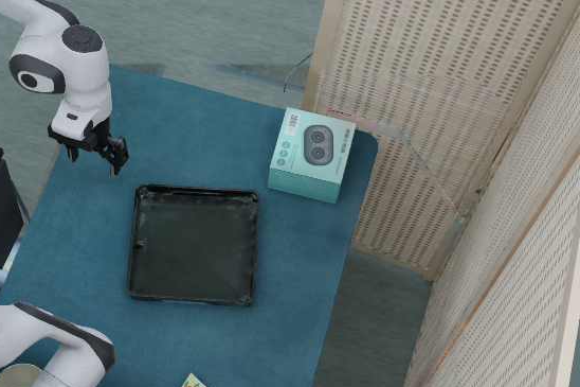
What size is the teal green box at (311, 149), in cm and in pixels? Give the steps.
True size ≈ 19.0 cm
Edges: (300, 195), (321, 114)
Size in the image = √((321 - 300)² + (195 - 114)²) = 84 px
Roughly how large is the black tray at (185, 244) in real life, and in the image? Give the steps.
True size ≈ 28.6 cm
Edges: (130, 241), (257, 249)
Size in the image = √((257 - 130)² + (249 - 241)²) = 127 px
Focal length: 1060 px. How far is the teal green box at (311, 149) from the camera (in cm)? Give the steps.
Distance from the camera = focal length × true size / size in the image = 1060 × 19.0 / 84 = 239.8 cm
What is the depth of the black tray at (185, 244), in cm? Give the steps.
Distance from the camera = focal length × true size / size in the image = 1060 × 28.6 / 127 = 238.7 cm
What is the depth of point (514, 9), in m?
2.107
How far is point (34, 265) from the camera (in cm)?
236.5
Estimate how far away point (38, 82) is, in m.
1.913
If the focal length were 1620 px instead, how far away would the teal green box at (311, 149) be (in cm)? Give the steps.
Distance from the camera = focal length × true size / size in the image = 1620 × 19.0 / 84 = 366.4 cm
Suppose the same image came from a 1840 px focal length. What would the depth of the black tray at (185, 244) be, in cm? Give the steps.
Distance from the camera = focal length × true size / size in the image = 1840 × 28.6 / 127 = 414.4 cm
